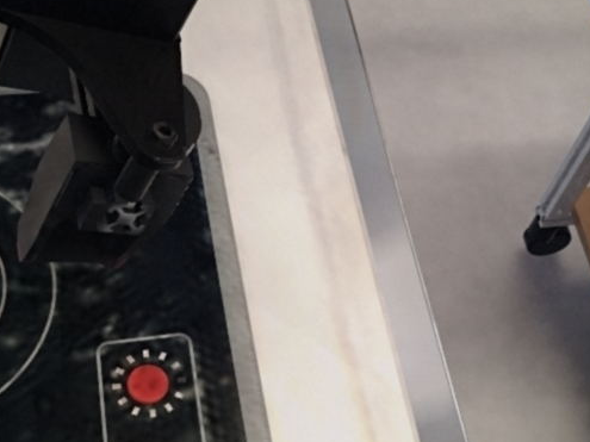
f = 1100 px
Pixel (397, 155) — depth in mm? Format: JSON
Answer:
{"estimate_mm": 1064}
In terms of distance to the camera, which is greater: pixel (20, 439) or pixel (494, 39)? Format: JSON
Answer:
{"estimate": "pixel (494, 39)"}
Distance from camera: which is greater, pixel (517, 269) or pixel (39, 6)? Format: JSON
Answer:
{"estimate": "pixel (517, 269)"}
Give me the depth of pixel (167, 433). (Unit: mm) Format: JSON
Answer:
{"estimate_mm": 320}
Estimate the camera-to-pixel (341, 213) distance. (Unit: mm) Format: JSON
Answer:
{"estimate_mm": 375}
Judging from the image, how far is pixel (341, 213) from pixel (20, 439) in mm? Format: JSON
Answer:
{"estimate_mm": 130}
